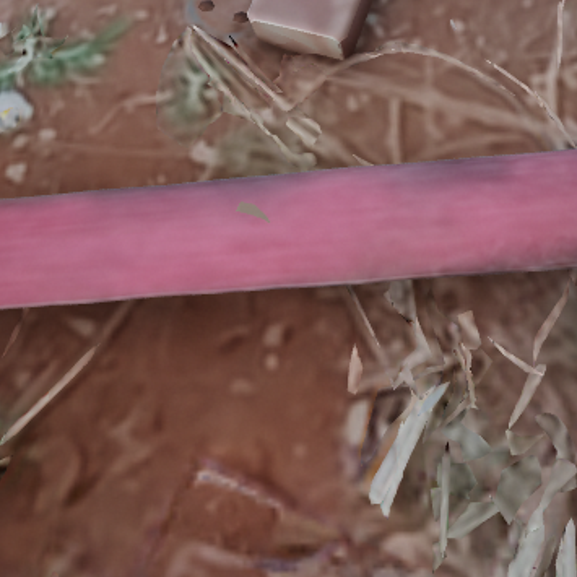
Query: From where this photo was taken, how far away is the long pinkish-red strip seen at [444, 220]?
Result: 0.183 meters from the camera.
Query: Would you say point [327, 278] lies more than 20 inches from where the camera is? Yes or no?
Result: no
